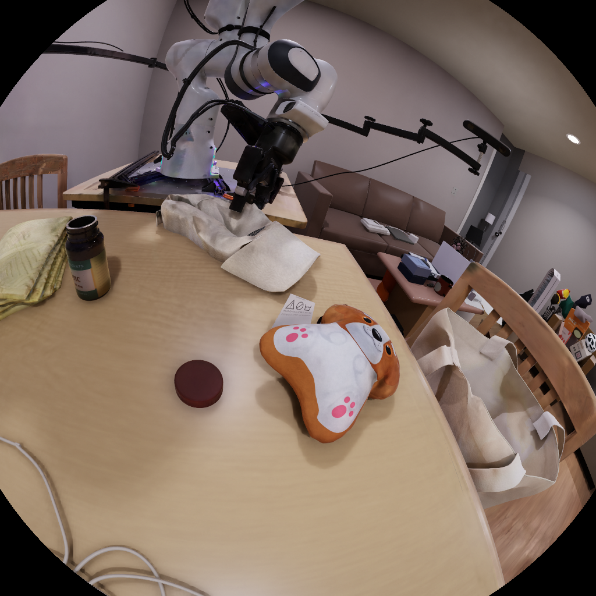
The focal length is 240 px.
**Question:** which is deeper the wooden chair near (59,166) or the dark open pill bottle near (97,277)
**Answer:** The wooden chair.

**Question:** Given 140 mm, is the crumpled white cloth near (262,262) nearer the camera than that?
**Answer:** No.

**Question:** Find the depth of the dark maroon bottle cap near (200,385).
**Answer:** 171 mm.

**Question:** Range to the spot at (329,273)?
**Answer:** 396 mm.

